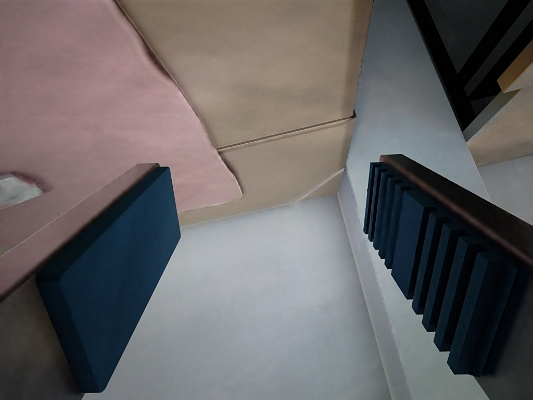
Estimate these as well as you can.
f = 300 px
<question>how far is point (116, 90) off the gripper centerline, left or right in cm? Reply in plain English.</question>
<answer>15.8 centimetres left, roughly.</answer>
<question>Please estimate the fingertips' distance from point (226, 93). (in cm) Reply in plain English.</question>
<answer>31.5 centimetres in a straight line.</answer>
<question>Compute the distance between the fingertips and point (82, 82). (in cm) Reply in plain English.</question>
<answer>I estimate 31.0 centimetres.</answer>
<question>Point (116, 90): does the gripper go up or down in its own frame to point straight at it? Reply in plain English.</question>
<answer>Move the gripper up.</answer>
